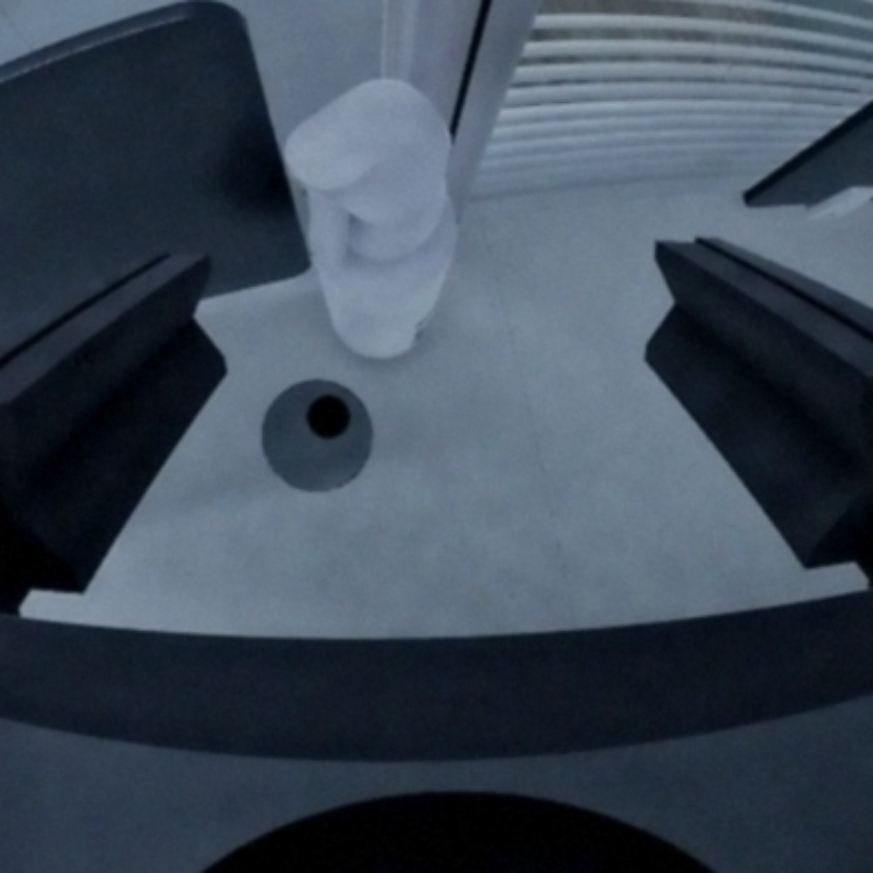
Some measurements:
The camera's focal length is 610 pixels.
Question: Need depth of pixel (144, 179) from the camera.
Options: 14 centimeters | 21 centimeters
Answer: 21 centimeters

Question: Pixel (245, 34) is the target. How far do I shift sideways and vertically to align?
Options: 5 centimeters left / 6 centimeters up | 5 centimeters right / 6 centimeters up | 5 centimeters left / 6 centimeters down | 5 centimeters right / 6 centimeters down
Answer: 5 centimeters left / 6 centimeters up

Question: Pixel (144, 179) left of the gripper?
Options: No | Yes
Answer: Yes

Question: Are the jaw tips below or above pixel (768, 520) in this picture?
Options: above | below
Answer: above

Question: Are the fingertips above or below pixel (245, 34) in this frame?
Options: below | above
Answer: below

